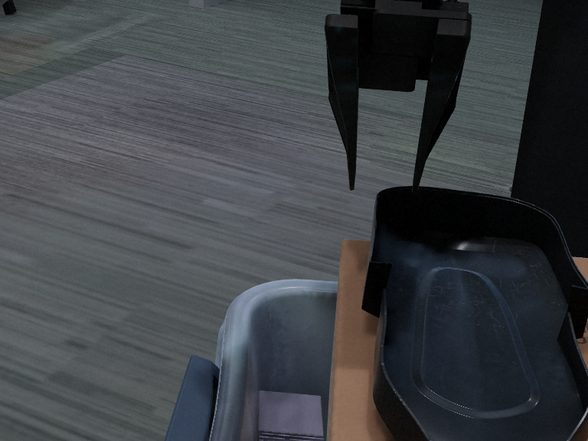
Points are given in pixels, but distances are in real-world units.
Measured point to point, pixel x=218, y=190 and pixel x=561, y=251 are 1.66 m apart.
Measured point to point, pixel x=555, y=284 and pixel x=385, y=32 are 0.22 m apart.
Measured point to point, pixel x=61, y=293 and pixel x=93, y=217 are 0.33 m apart.
Pixel x=93, y=217 is at a depth of 2.14 m.
Pixel x=218, y=190 appears at a camera distance of 2.31 m.
Between pixel x=57, y=148 and pixel x=61, y=293, the one that comes first in depth is pixel x=61, y=293.
The z-distance from the camera to pixel x=555, y=284 is 0.70 m.
